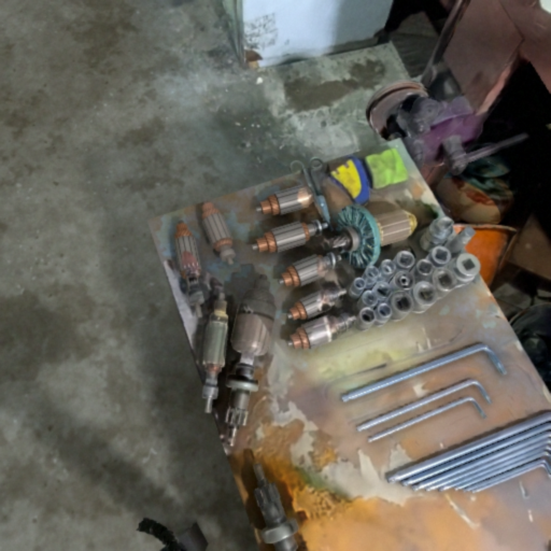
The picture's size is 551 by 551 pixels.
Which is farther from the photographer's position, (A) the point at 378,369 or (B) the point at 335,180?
(B) the point at 335,180

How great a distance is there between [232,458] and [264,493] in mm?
61

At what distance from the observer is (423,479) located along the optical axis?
1.742 ft

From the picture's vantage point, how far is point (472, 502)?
529mm

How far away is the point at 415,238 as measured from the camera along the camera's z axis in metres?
0.645

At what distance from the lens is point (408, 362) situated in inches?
22.98

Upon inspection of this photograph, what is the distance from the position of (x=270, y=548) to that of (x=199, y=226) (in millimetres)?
401

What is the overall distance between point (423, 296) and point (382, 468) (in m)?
0.216

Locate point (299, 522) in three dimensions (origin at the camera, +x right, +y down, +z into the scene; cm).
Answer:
(2.7, 27.4, 51.6)

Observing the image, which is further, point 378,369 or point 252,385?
point 378,369

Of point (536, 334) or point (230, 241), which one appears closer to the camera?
point (230, 241)

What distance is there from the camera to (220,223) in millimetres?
611

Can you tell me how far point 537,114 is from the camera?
124.9 cm

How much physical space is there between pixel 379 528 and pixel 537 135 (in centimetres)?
112.0

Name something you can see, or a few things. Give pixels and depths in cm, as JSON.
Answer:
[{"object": "socket", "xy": [384, 314], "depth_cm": 58.6}, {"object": "hex key", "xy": [510, 433], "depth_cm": 54.8}, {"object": "small armature", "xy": [315, 307], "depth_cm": 57.8}, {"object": "motor armature", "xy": [185, 269], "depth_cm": 58.8}]

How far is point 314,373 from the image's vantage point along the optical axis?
1.886 feet

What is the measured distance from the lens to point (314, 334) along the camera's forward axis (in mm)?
558

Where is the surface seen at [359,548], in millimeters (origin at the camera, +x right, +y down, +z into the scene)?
(93, 299, 509)
